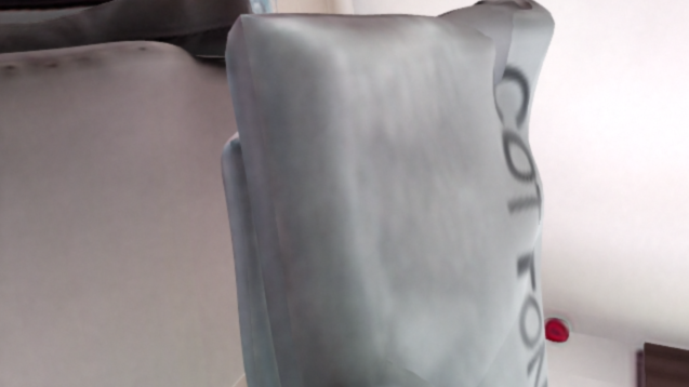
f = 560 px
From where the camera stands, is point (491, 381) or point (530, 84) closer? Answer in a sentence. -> In the comparison between point (491, 381) and point (530, 84), the closer to the camera is point (491, 381).
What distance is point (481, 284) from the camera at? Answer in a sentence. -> Point (481, 284) sits 5.5 inches from the camera.
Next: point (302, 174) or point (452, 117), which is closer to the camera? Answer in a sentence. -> Of point (302, 174) and point (452, 117), nearest the camera position is point (302, 174).
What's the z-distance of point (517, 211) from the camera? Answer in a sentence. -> The depth of point (517, 211) is 6.6 inches.
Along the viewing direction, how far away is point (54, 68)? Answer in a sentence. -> The distance from the camera to point (54, 68) is 9.0 inches.
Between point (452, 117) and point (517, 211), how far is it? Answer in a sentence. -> Going straight from point (517, 211) to point (452, 117) covers 1.8 inches.
